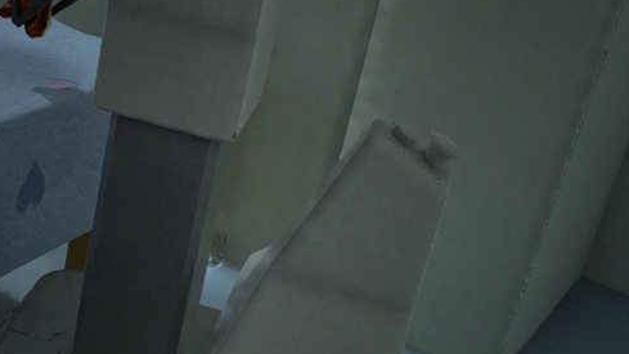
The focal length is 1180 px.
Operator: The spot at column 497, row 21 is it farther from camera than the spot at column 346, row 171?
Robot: yes
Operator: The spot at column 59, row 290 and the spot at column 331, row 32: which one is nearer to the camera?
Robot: the spot at column 59, row 290
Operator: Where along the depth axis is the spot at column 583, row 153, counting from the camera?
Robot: approx. 2.09 m
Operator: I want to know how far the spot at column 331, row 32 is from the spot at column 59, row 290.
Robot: approx. 0.74 m
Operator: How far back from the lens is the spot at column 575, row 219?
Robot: approx. 2.30 m
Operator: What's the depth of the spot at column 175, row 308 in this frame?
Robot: approx. 1.32 m
